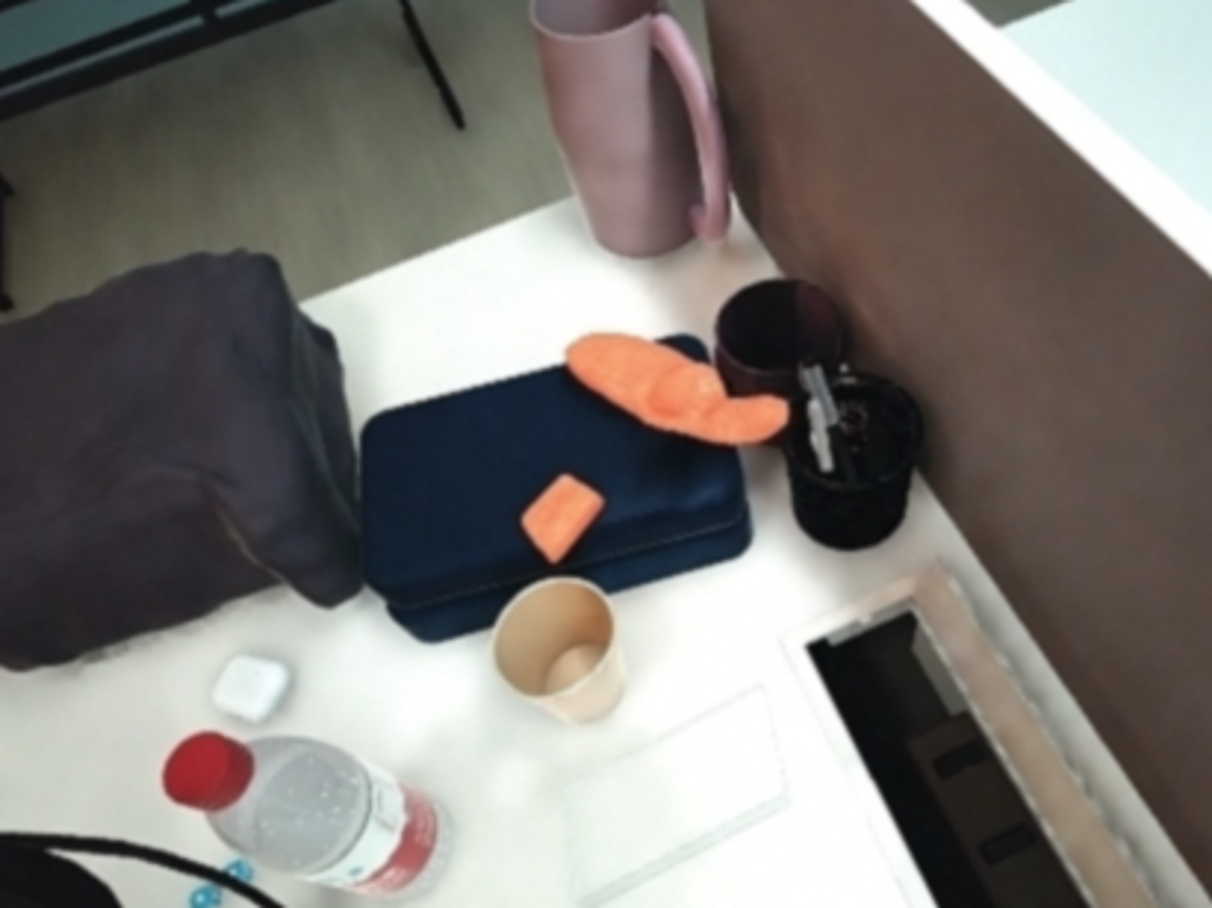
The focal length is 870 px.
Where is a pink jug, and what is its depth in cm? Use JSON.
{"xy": [656, 107], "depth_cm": 67.4}
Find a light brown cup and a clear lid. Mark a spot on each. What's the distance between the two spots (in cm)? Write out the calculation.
Light brown cup: pixel (541, 635), depth: about 57.1 cm
Clear lid: pixel (691, 794), depth: about 52.2 cm
Offset across the image: about 13.1 cm
Depth offset = 57.1 - 52.2 = 4.9 cm
Straight-line distance = sqrt(offset across the image^2 + depth offset^2) = sqrt(13.1^2 + 4.9^2) = 14.0 cm
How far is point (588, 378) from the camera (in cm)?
58.7
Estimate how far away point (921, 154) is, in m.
0.43
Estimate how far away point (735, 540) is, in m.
0.61
